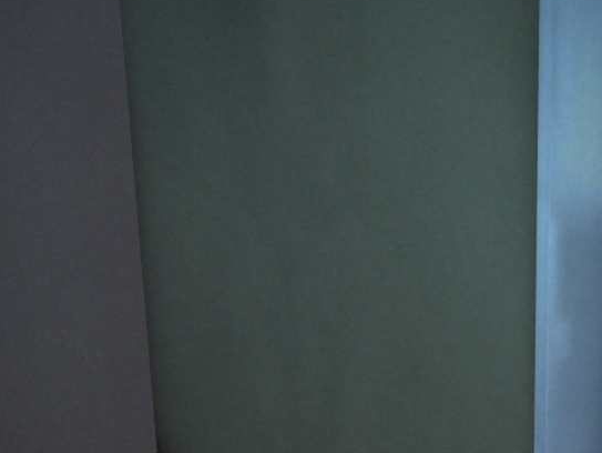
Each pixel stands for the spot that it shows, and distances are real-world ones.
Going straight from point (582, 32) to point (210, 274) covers 191 centimetres.
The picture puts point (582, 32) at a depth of 226 centimetres.
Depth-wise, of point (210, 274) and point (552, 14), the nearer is point (552, 14).
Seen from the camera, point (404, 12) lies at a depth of 270 centimetres.
